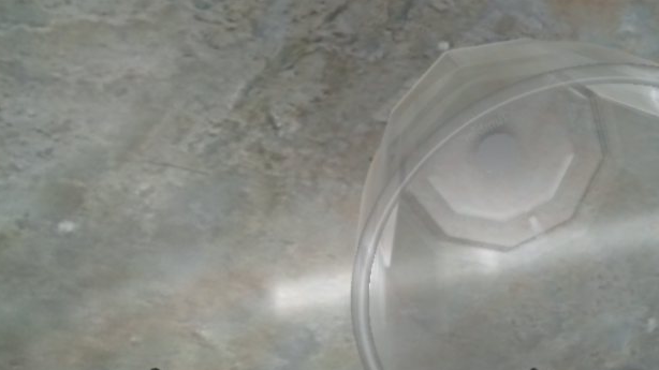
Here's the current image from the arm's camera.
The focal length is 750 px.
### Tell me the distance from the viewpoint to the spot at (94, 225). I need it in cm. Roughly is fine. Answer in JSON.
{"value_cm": 22}

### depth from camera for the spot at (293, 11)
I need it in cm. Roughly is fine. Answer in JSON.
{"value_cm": 20}

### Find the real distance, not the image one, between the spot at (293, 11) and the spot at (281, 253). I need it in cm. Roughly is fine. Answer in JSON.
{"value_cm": 7}

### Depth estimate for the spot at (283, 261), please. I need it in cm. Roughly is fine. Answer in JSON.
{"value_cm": 23}

